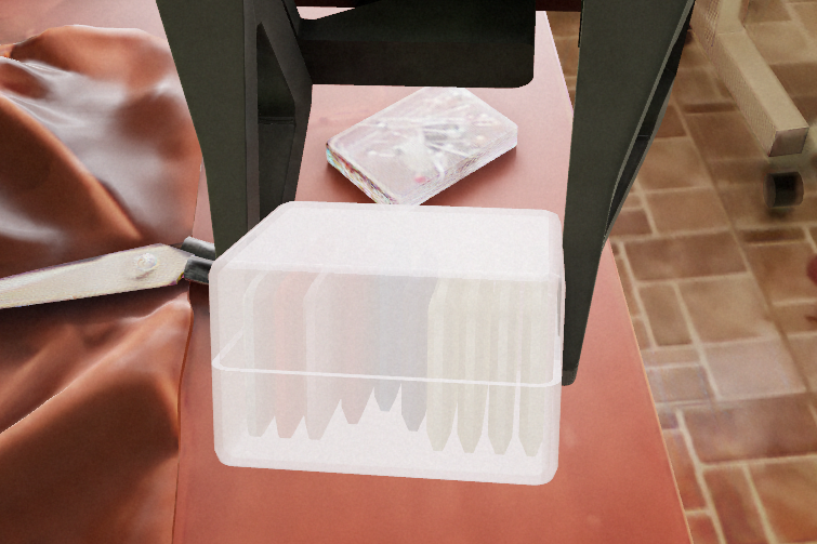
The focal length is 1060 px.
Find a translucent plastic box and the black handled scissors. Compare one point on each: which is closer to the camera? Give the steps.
Translucent plastic box: at (315, 363), depth ~ 16.2 cm
Black handled scissors: at (146, 269), depth ~ 44.6 cm
Comparison: 16.2 < 44.6
Closer to the camera: translucent plastic box
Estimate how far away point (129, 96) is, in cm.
53.6
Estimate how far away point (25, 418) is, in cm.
38.5
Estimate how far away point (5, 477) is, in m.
0.38
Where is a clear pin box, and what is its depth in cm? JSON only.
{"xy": [406, 164], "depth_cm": 48.6}
